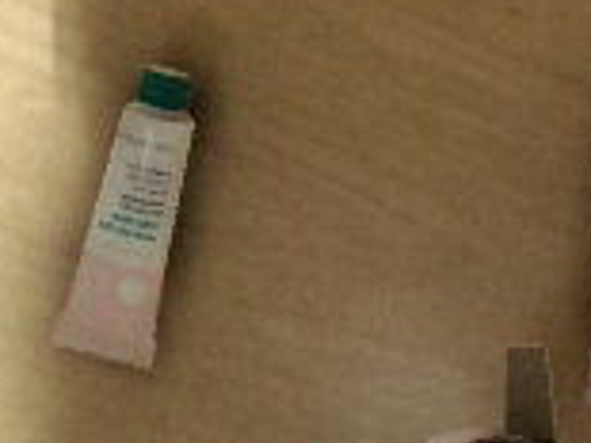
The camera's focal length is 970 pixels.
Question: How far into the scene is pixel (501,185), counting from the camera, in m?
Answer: Close to 0.233 m.

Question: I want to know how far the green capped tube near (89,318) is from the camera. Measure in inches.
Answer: 10.0 in or so.

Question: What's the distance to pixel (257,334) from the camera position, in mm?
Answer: 252 mm, roughly.

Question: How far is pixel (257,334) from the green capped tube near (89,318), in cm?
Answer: Approximately 3.9 cm.

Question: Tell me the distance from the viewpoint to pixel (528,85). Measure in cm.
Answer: Depth: 22.8 cm.

